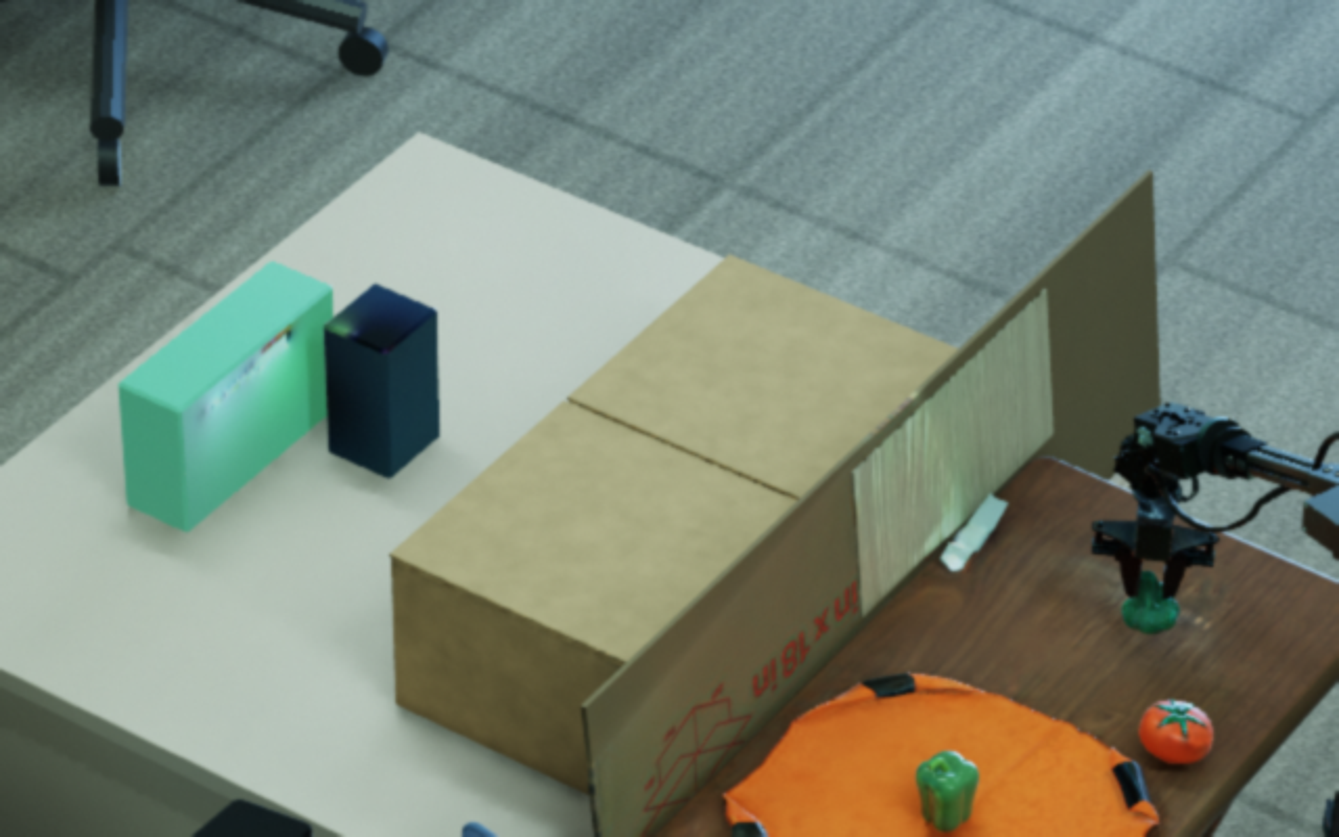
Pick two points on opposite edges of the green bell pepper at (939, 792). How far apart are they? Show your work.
Real size ≈ 4.6 cm
Edges: (918, 792), (977, 792)
Size in pixels = 977 - 918 = 59 px
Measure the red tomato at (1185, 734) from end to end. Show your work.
Real size ≈ 5.9 cm
Edges: (1140, 724), (1212, 740)
Size in pixels = √((1212 - 1140)² + (740 - 724)²) = 74 px
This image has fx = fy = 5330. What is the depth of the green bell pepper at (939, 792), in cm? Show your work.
Distance from the camera = focal length · real size / size in pixels = 5330 · 4.6 / 59 = 415.6 cm
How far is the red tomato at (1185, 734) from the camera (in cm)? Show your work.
Distance from the camera = focal length · real size / size in pixels = 5330 · 5.9 / 74 = 425.0 cm
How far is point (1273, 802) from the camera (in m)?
5.371
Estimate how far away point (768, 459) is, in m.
4.497
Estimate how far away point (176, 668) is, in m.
4.536
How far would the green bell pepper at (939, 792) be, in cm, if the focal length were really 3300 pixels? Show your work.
Distance from the camera = focal length · real size / size in pixels = 3300 · 4.6 / 59 = 257.3 cm
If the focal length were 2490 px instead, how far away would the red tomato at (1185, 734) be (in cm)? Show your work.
Distance from the camera = focal length · real size / size in pixels = 2490 · 5.9 / 74 = 198.5 cm
